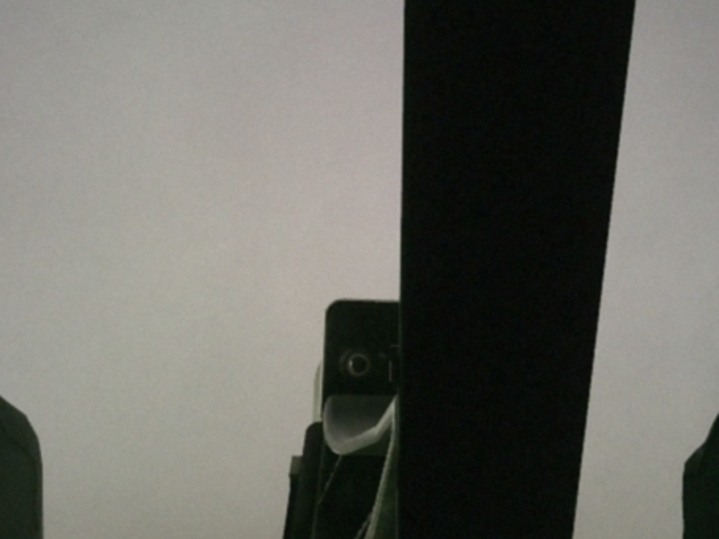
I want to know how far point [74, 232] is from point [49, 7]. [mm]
123 mm.
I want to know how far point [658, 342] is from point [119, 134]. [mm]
309 mm.
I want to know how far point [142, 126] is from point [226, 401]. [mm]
156 mm.
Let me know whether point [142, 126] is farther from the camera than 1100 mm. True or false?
False.
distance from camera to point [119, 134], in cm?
64.3 cm.
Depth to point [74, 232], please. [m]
0.653 m.
